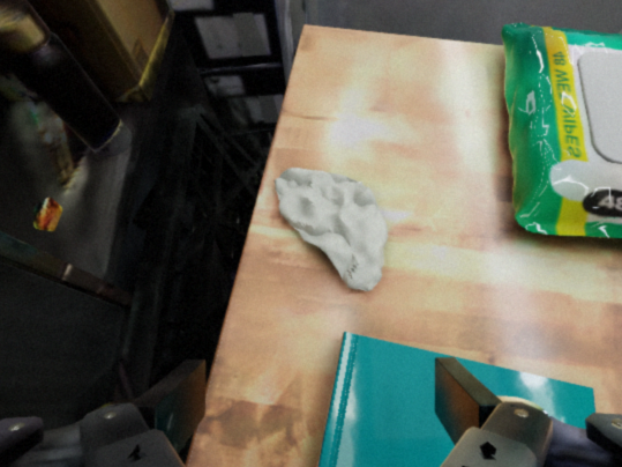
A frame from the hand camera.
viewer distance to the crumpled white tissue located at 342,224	26.0 cm
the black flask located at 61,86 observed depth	47.6 cm
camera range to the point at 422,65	35.0 cm
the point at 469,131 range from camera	31.1 cm
